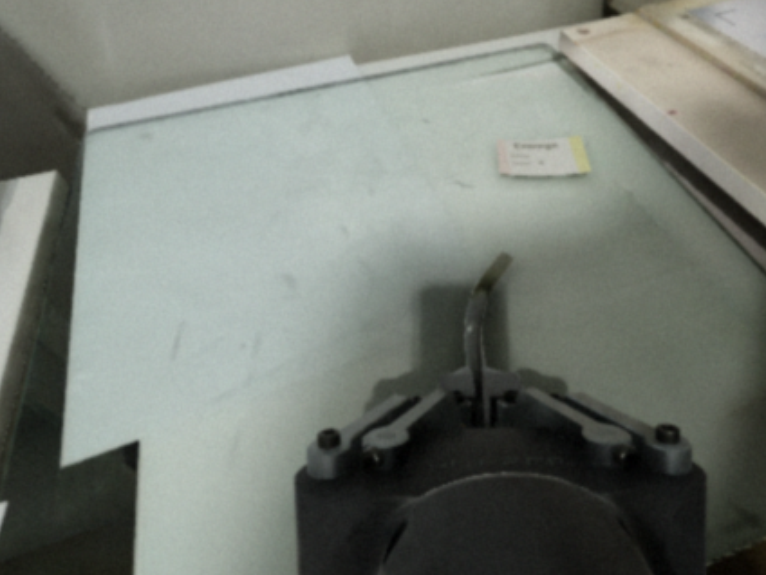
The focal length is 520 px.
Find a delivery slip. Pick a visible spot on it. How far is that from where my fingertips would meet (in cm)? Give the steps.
Where the fingertips would meet: pixel (474, 372), depth ~ 23.4 cm
Delivery slip: pixel (530, 161), depth ~ 34.0 cm
Ahead = object depth - fingertip depth = 34.0 - 23.4 = 10.6 cm
Right of the fingertips ~ 4.3 cm
Down from the fingertips ~ -11.4 cm
Distance = sqrt(ahead**2 + right**2 + down**2) = sqrt(10.6**2 + 4.3**2 + (-11.4)**2) = 16.1 cm
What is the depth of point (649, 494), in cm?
10.6
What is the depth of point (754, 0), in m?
0.409
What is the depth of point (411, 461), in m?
0.122
